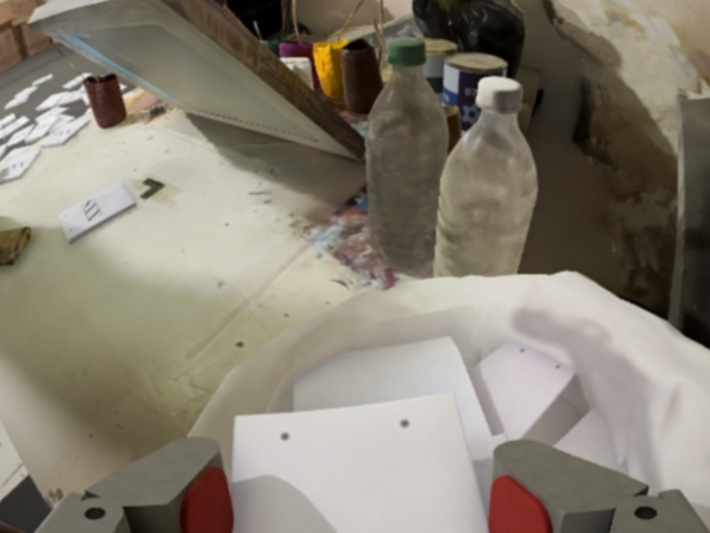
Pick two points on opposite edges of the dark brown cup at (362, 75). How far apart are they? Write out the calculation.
Real span ~ 6.5 cm
Edge pixels: (342, 78), (381, 74)
Span in the image = sqrt((381 - 342)**2 + (78 - 74)**2) = 39 px
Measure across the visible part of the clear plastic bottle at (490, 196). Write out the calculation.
Real span ~ 7.0 cm
Edge pixels: (440, 192), (535, 200)
Span in the image = sqrt((535 - 440)**2 + (200 - 192)**2) = 95 px
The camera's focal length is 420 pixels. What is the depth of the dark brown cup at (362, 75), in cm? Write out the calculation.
Depth = focal length * real span / span in the image = 420 * 6.5 / 39 = 70.0 cm
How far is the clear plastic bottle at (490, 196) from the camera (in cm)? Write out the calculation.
Depth = focal length * real span / span in the image = 420 * 7.0 / 95 = 30.9 cm
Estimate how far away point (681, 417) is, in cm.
14.0
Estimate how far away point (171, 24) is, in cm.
28.2
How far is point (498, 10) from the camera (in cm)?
64.9
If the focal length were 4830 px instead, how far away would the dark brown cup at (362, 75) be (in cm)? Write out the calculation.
Depth = focal length * real span / span in the image = 4830 * 6.5 / 39 = 805.0 cm
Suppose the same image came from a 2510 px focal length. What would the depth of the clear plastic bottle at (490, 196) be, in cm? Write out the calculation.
Depth = focal length * real span / span in the image = 2510 * 7.0 / 95 = 184.9 cm
